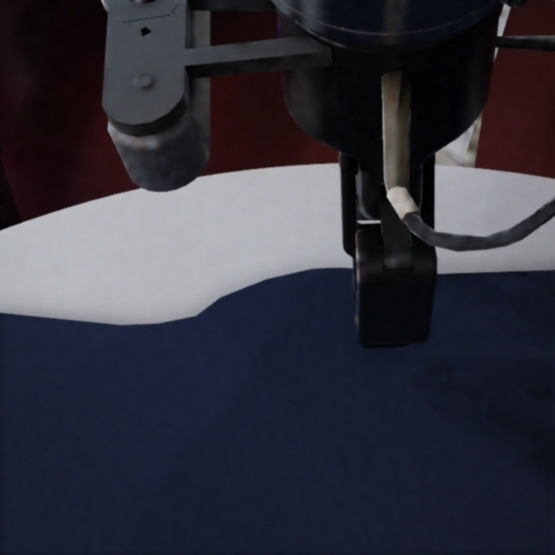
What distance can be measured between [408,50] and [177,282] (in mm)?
231

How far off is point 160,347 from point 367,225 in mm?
123

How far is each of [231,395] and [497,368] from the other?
0.116 meters

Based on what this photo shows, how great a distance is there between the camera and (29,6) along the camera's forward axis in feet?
4.523

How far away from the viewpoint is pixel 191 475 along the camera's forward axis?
54.4 centimetres

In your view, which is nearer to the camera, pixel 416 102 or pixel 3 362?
pixel 416 102

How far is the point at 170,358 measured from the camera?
22.63 inches

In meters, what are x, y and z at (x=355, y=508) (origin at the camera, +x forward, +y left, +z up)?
(0.534, -0.032, -0.094)

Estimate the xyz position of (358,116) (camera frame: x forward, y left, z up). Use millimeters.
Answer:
(436, -27, 54)

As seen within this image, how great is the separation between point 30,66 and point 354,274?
38.19 inches

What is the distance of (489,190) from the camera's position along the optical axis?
2.069ft

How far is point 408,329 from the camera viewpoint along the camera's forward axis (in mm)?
488

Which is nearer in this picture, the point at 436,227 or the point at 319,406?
the point at 319,406

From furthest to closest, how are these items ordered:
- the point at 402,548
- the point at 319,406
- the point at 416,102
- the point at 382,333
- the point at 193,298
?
the point at 193,298 > the point at 319,406 > the point at 402,548 > the point at 382,333 > the point at 416,102

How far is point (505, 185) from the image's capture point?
63.2cm

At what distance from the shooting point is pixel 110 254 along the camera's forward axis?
62.0 cm

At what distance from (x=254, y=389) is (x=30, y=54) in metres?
0.918

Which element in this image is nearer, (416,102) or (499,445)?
(416,102)

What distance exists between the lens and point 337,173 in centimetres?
64.1

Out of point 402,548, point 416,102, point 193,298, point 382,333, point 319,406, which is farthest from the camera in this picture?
point 193,298

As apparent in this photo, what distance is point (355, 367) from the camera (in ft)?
1.871

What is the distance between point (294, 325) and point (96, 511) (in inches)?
4.71

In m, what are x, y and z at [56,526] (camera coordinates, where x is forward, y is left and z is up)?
(0.533, 0.090, -0.101)
